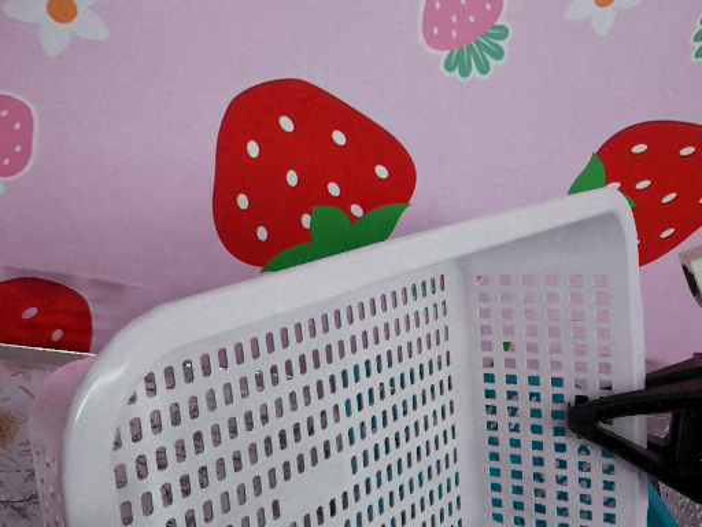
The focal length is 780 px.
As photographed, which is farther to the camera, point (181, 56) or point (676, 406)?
point (181, 56)

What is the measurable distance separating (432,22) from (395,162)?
4.66 inches

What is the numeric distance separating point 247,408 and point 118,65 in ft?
0.966

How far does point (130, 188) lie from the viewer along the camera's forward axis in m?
0.596

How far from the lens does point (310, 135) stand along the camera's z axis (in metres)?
0.606

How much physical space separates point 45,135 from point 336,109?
0.697 ft

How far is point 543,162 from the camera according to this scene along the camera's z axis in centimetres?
67.6

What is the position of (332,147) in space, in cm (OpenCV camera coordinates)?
(-1.5, -9.2, 61.7)

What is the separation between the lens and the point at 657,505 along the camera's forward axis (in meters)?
0.614

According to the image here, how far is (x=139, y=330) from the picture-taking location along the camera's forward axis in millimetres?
195

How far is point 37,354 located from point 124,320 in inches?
2.94

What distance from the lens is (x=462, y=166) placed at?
0.658m

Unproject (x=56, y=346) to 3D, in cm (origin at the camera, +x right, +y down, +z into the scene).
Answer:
(-25.4, 7.2, 67.2)

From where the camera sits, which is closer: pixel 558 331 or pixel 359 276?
pixel 359 276

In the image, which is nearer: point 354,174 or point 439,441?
point 439,441

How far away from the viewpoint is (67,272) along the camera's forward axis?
0.628m

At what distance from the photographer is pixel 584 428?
0.448 meters

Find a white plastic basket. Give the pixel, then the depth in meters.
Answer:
(576, 240), 0.438 meters
